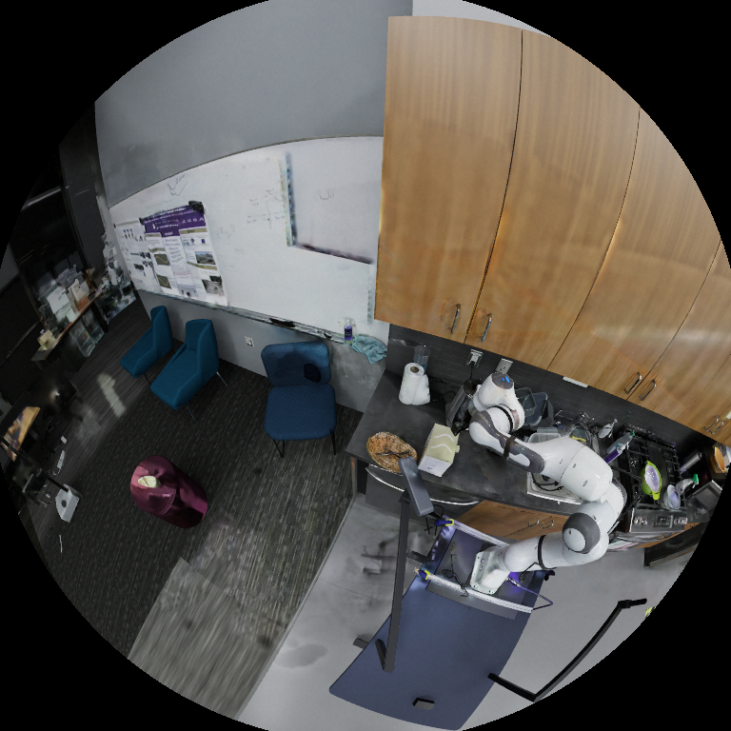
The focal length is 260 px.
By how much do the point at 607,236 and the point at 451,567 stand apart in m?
1.281

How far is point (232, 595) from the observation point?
112.6 cm

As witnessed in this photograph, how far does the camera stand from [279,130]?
909mm

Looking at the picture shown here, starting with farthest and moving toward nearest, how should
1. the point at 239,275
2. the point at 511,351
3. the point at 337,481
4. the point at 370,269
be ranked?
the point at 337,481
the point at 239,275
the point at 370,269
the point at 511,351

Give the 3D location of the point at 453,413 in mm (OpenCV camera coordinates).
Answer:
(420, 229, 1181)

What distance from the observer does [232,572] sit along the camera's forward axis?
4.108 ft

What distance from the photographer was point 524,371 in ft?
3.874

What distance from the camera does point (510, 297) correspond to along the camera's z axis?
701mm

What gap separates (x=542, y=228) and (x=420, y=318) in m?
0.507

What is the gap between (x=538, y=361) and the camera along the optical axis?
31.40 inches

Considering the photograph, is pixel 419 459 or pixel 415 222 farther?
pixel 419 459

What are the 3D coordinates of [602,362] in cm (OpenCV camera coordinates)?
(86.3, -1.2, 66.8)

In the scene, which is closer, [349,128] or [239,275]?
[349,128]

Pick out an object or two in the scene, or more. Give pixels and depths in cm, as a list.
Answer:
- blue chair (296, 381): 188.5 cm
- wooden cabinet (431, 78): 34.9 cm
- pouf (172, 507): 120.2 cm
- brown wicker basket (399, 444): 112.4 cm
- paper towel roll (414, 394): 126.6 cm

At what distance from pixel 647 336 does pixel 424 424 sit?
42.06 inches

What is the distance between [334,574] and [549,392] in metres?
1.754

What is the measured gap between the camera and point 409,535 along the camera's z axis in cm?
155.1

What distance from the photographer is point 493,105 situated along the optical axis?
350 mm
